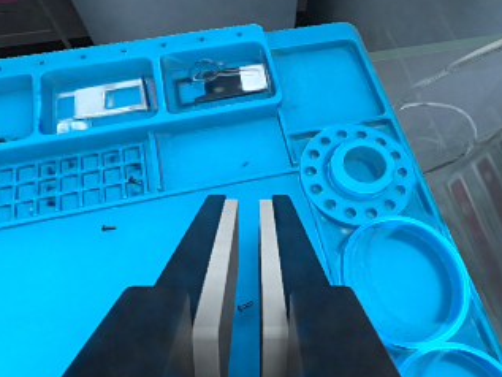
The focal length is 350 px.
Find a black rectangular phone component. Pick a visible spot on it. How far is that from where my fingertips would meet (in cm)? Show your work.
Where the fingertips would meet: at (248, 231), depth ≈ 8.8 cm
Black rectangular phone component: at (243, 83), depth ≈ 13.5 cm
Forward = object depth - fingertip depth = 13.5 - 8.8 = 4.7 cm
Right of the fingertips ≈ -0.5 cm
Down from the fingertips ≈ -5.6 cm
Distance = √(forward² + right² + down²) = √(4.7² + (-0.5)² + (-5.6)²) = 7.3 cm
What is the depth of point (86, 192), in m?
0.118
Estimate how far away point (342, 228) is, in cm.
11.6
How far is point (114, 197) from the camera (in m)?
0.118
